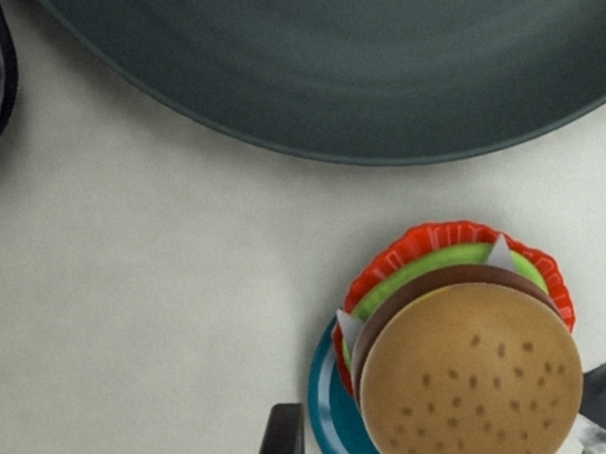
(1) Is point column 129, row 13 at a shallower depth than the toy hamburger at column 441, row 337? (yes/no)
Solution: No
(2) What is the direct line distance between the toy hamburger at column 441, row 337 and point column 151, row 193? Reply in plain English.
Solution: The Euclidean distance from the toy hamburger at column 441, row 337 to point column 151, row 193 measures 12.2 cm.
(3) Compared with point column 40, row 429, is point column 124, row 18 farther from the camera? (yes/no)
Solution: No
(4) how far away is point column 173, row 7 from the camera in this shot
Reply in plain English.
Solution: The distance between the camera and point column 173, row 7 comes out to 22.6 cm.
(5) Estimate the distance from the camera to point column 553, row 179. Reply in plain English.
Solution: The range from the camera to point column 553, row 179 is 23.2 cm.
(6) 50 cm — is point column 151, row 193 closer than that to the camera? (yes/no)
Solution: Yes
